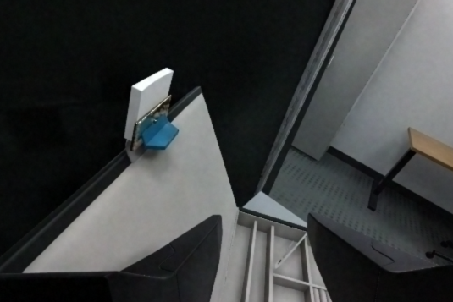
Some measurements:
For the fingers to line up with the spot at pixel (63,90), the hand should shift 14.8 cm to the left.
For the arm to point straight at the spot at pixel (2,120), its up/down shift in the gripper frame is 4.5 cm up.
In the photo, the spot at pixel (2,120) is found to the left of the gripper.
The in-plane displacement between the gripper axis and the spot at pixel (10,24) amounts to 14.8 cm to the left and 10.1 cm up.
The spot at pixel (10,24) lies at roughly 13.4 cm from the camera.
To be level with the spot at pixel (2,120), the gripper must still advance 6.2 cm.
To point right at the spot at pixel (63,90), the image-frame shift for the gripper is up.
